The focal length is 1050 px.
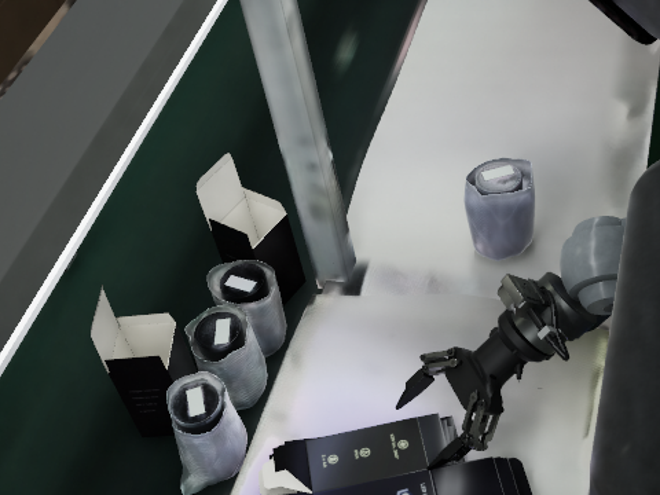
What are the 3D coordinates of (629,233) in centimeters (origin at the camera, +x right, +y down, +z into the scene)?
(20.3, -1.0, 71.6)

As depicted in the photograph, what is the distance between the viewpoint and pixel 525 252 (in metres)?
1.470

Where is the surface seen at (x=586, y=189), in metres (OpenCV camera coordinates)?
(0.375, -0.085, 1.536)

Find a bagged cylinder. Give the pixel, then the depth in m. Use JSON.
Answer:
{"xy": [505, 223], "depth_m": 1.406}

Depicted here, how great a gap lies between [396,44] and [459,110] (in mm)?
261

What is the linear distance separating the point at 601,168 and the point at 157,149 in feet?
2.465

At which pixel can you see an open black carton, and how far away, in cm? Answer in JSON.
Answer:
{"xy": [158, 365], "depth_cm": 126.8}

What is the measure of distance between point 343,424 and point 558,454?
267 millimetres

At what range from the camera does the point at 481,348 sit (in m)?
1.178

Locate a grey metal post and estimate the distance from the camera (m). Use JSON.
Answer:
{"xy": [296, 80], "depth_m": 1.240}

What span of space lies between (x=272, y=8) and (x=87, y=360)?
0.611 meters

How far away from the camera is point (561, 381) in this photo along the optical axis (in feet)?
4.290

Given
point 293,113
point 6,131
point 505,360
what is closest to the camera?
point 6,131

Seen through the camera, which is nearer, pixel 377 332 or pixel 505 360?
pixel 505 360

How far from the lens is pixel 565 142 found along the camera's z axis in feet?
5.297

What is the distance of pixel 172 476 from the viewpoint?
133.4 centimetres

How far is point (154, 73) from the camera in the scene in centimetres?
63.5

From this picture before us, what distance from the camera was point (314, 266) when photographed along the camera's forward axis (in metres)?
1.484

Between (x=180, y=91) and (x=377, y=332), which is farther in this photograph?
(x=180, y=91)

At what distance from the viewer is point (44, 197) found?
548 mm
